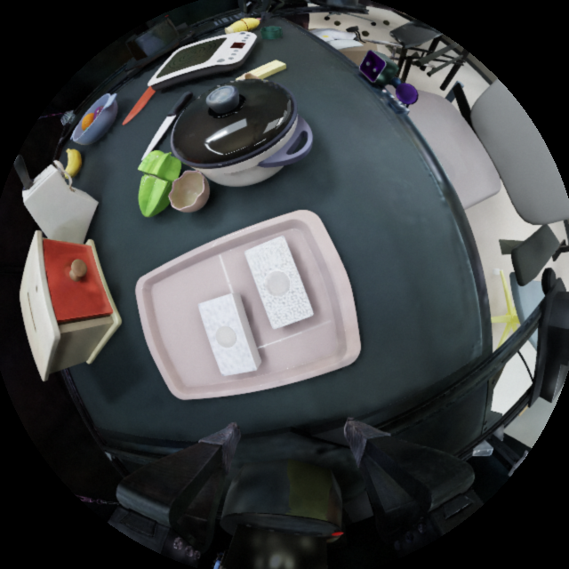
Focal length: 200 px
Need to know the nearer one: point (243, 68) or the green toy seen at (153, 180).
green toy seen at (153, 180)
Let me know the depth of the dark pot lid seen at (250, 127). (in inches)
4.7
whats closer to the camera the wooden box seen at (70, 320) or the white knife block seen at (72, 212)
wooden box
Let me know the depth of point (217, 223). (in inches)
7.7
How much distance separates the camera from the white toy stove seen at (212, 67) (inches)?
6.6
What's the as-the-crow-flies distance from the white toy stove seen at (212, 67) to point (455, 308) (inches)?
18.2
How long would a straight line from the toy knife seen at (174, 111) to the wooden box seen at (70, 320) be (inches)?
12.0
